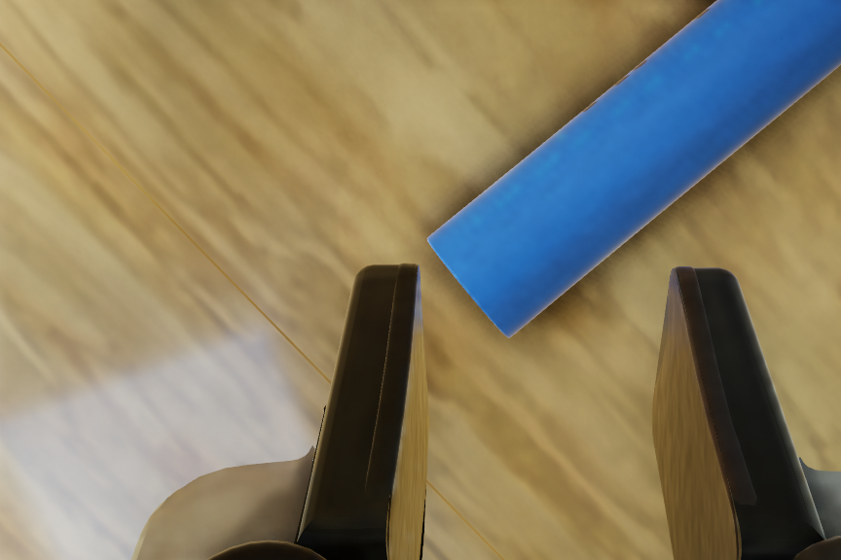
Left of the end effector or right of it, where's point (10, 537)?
left

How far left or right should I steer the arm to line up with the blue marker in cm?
right 0.9

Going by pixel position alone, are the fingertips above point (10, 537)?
yes

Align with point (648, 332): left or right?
right

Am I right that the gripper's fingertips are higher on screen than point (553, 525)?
yes

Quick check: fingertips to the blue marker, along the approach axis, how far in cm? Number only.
3.0

